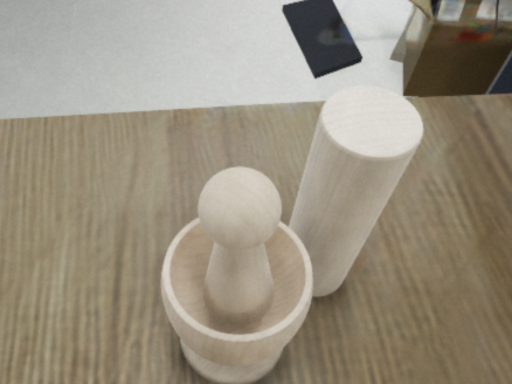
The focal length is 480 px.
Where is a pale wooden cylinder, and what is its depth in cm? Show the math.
Location: (329, 219)
Endpoints: (305, 166), (382, 209)
Span in pixels = sqrt((382 - 305)**2 + (209 - 166)**2) = 88 px
True span ~ 2.8 cm
Distance = focal length * true span / span in pixels = 480 * 2.8 / 88 = 15.3 cm
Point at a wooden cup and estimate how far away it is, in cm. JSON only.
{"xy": [256, 357], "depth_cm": 14.4}
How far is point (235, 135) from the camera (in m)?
0.252
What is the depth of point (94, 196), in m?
0.230
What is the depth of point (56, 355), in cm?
18.8
